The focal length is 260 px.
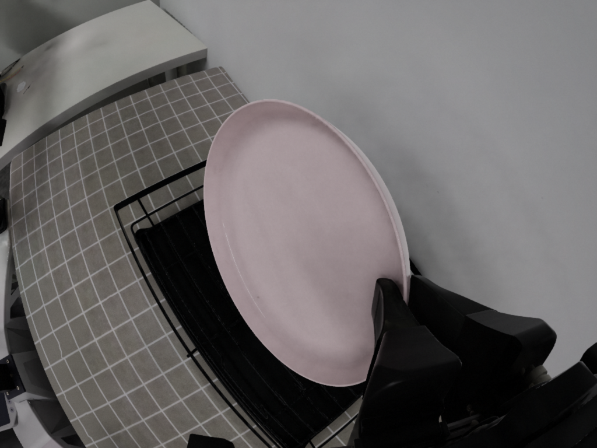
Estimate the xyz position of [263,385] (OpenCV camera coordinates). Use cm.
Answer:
(-5.0, 23.5, 32.6)

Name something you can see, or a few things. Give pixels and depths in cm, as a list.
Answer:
- pink plate (295, 251): 16.4 cm
- black dish rack (179, 175): 30.0 cm

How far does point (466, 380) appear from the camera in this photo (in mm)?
61

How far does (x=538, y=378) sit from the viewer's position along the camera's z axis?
3.9 cm

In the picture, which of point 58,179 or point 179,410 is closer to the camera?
point 179,410

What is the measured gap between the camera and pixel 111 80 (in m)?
0.479

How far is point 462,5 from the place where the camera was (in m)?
0.138

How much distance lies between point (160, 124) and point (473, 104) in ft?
1.759

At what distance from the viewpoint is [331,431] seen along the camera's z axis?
0.326 meters

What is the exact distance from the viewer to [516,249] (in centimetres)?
20.5

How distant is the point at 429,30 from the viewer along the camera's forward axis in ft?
0.589

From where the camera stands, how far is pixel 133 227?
0.374 m

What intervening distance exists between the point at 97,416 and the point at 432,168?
589 mm

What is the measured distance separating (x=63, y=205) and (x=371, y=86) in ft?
1.793

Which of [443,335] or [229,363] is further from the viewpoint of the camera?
[229,363]

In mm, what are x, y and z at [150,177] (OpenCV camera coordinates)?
(-268, -85, 415)

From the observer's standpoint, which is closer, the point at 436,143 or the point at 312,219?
the point at 312,219

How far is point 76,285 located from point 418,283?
46.9 centimetres
